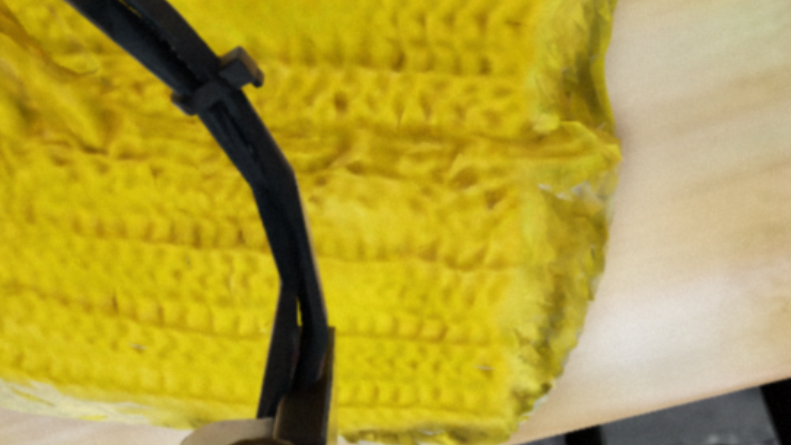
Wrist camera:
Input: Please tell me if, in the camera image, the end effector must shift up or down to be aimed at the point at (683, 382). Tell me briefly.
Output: Down, in the camera frame.
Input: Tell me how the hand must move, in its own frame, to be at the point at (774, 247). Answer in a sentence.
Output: The fingertips will meet the point at (774, 247) after a gripper-frame move of 6.9 centimeters right, 1.9 centimeters down and 11.0 centimeters forward.
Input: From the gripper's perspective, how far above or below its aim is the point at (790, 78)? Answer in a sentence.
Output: Jog 3.0 centimeters up.
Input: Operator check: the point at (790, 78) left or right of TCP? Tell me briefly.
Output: Right, judging by the image.
